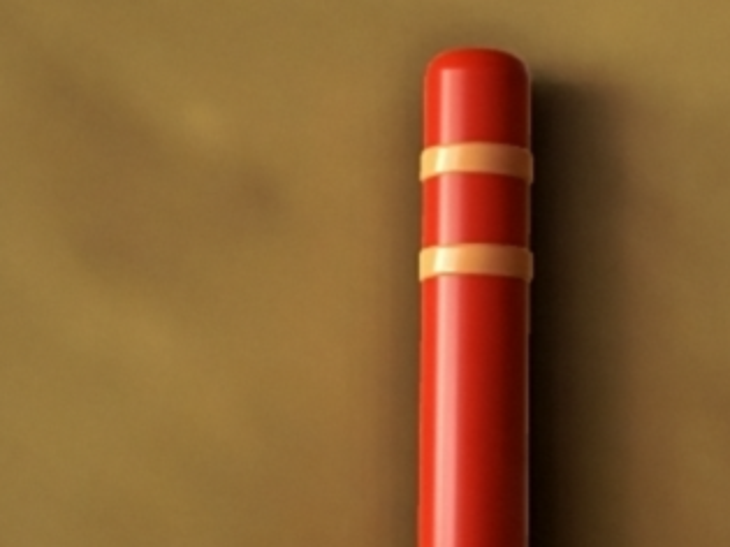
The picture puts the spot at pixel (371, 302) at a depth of 5 inches.
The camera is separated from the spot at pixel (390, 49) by 5 inches.
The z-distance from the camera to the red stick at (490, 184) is 5 inches.
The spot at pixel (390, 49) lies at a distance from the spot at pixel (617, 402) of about 1 inch.
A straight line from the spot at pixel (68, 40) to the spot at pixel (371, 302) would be 1 inch long.
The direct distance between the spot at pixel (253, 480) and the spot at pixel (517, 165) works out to 1 inch.
